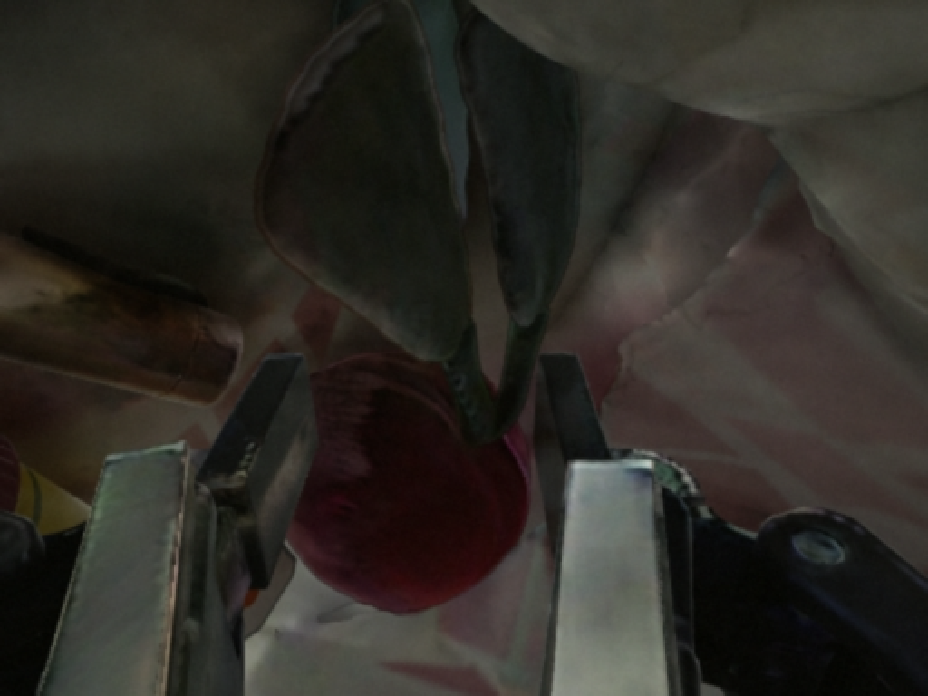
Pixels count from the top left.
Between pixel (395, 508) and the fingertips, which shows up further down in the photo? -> pixel (395, 508)
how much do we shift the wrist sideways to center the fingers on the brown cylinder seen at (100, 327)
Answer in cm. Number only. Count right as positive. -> -6.9
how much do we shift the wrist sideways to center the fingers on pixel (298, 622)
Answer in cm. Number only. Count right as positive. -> -5.4
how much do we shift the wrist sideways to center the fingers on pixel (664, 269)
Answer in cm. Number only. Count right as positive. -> 7.4
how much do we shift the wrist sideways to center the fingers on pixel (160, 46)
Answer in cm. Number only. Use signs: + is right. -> -5.3
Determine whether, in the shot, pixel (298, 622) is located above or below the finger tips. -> below
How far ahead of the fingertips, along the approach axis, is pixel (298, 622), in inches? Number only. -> 1.9
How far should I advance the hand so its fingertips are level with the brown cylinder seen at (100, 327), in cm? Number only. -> 1.4
